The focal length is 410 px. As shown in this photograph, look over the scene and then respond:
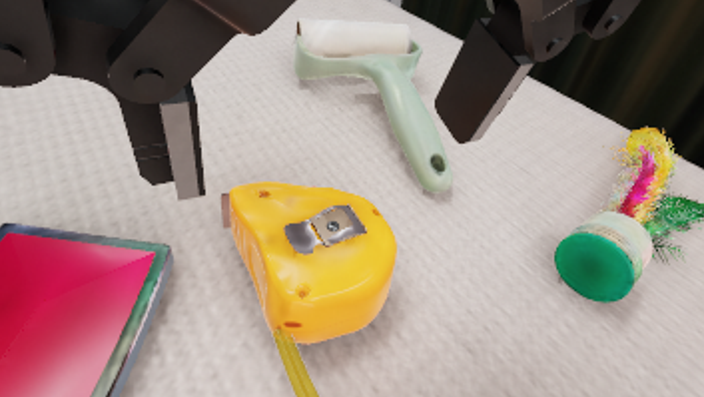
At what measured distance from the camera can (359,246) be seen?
0.178 m

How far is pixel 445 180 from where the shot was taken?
0.255 meters

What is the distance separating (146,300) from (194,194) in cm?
9.6

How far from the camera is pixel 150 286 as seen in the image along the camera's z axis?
0.601ft

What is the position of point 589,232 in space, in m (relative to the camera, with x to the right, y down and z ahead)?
(0.120, 0.016, 0.209)

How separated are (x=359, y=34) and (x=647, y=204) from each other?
242mm

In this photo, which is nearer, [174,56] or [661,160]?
[174,56]

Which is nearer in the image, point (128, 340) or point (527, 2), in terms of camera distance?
point (527, 2)

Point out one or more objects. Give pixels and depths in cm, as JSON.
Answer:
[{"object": "lint roller", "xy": [419, 140], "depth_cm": 26.6}, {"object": "orange tape measure", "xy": [298, 272], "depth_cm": 16.7}, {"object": "colourful tufted cylinder", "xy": [603, 258], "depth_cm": 20.4}]

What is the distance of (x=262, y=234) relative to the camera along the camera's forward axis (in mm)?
178

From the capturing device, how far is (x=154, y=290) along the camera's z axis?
182mm

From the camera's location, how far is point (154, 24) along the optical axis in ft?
0.206

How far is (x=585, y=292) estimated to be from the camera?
0.219 metres

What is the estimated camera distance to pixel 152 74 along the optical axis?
2.70 inches

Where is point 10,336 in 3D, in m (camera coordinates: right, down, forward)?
(-0.126, 0.050, 0.160)

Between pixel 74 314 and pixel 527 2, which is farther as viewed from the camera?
pixel 74 314

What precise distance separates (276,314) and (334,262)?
3.0 centimetres
